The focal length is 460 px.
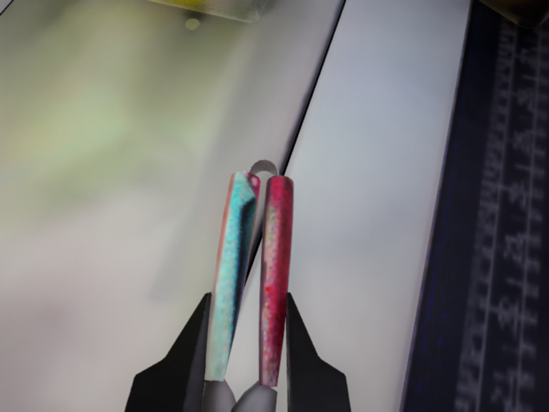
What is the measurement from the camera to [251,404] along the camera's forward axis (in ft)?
0.394

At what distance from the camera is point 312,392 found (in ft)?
0.319

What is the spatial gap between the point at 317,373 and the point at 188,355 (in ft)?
0.098

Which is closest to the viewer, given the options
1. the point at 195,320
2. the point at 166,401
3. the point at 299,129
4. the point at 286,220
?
the point at 166,401

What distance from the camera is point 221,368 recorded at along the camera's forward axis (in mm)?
123

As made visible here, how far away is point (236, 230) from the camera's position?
0.449 feet

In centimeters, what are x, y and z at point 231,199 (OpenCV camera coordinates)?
(-1.3, -0.2, 14.2)

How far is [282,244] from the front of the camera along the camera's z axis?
0.136 metres

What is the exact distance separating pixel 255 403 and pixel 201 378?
0.63 inches

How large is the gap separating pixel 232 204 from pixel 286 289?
3.0cm

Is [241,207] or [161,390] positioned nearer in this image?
[161,390]

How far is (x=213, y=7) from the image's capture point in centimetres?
22.3

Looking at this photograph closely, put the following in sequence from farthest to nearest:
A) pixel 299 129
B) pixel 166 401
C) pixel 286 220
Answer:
pixel 299 129, pixel 286 220, pixel 166 401

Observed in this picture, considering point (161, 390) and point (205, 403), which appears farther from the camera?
point (205, 403)

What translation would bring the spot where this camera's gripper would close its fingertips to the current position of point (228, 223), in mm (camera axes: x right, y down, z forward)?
(-6, -21, 3)

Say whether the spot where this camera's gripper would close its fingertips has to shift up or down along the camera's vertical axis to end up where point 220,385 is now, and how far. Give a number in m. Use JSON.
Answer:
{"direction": "down", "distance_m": 0.021}

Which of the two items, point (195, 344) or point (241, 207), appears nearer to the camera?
point (195, 344)

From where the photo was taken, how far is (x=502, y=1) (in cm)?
22.3

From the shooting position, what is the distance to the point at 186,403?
3.79 inches

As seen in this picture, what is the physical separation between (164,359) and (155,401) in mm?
11

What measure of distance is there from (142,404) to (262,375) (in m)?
0.036

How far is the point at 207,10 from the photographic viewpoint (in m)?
0.226

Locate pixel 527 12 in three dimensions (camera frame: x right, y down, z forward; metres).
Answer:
(0.119, -0.091, 0.217)

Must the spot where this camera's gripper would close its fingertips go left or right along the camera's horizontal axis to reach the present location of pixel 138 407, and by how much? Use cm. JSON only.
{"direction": "left", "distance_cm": 2.0}

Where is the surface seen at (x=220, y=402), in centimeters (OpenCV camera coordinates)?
(-1.4, 5.1, 12.1)

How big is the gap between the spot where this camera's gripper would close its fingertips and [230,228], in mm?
20
